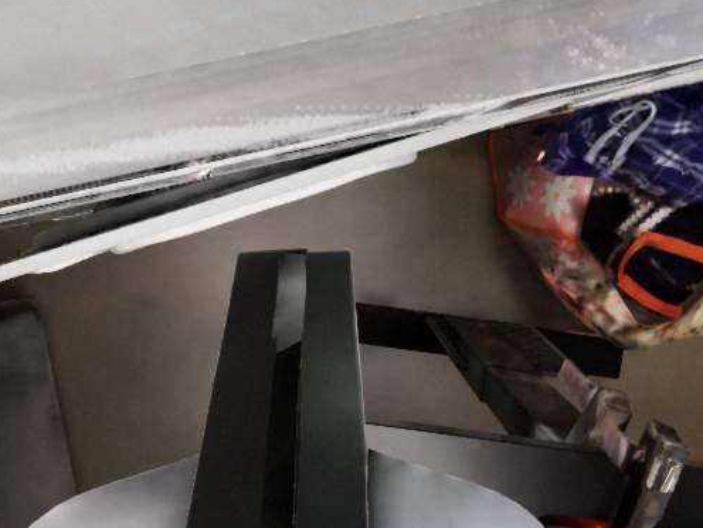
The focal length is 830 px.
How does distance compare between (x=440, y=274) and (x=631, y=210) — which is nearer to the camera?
(x=631, y=210)

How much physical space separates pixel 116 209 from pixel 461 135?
30.7cm

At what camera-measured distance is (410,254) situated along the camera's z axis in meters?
1.59

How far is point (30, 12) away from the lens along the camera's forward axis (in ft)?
0.22

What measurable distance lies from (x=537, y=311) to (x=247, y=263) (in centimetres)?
157.8

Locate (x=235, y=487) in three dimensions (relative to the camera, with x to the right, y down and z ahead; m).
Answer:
(-0.007, 0.014, 0.052)

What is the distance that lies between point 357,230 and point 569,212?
15.67 inches

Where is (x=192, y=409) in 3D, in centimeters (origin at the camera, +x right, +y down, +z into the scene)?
(-31.0, 28.2, 161.6)

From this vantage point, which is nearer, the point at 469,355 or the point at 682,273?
the point at 469,355

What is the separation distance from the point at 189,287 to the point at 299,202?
26.8 centimetres

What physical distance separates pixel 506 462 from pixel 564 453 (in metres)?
0.04

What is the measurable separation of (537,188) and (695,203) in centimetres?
26.1

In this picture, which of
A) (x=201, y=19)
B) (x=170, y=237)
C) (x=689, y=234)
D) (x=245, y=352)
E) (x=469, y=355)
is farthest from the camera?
(x=689, y=234)

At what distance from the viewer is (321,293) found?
0.227 ft

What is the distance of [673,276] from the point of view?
1.33 metres

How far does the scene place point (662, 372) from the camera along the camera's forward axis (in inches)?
63.95

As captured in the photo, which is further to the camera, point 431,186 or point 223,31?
point 431,186

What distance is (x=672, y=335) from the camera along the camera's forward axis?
1.38m

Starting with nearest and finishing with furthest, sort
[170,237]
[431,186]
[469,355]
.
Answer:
[170,237]
[469,355]
[431,186]

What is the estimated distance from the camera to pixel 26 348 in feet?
4.85

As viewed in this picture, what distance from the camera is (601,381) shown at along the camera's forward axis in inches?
63.94

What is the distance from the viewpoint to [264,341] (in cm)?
6.4

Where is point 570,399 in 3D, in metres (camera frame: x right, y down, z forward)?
(0.424, 0.262, 1.627)
